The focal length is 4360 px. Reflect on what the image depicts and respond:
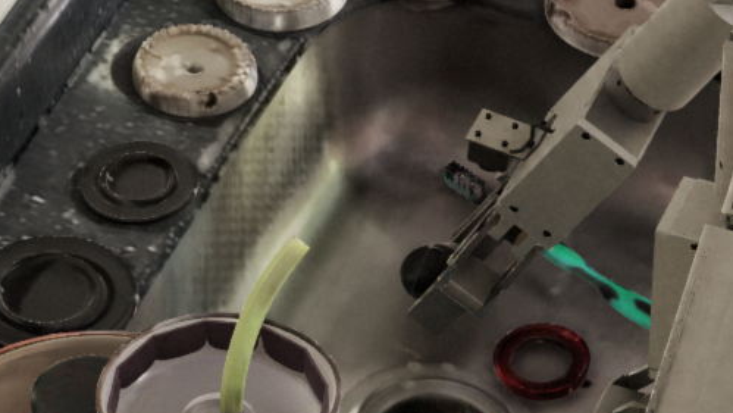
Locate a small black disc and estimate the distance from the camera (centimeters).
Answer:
[166,191], 243.5 centimeters

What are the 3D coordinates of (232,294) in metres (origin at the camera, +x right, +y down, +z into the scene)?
(-0.077, 0.051, 2.517)

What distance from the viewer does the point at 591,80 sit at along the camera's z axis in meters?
2.40

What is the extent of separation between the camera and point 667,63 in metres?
2.32

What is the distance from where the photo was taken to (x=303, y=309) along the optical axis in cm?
255.8

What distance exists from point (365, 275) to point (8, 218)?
0.25 meters

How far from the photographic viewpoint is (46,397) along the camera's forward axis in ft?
6.99

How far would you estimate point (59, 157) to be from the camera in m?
2.47

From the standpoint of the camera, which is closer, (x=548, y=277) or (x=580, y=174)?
(x=580, y=174)

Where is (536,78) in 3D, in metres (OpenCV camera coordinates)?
(0.101, -0.076, 2.589)

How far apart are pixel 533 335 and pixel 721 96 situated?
0.66 metres

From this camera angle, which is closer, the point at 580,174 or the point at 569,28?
the point at 580,174

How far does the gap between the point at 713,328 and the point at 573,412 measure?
2.254 ft

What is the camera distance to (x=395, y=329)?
255.9cm

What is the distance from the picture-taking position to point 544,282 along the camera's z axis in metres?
2.58

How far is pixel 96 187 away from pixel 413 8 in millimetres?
254

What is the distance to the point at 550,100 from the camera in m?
2.60

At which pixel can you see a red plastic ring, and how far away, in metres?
[582,353], 2.531 metres
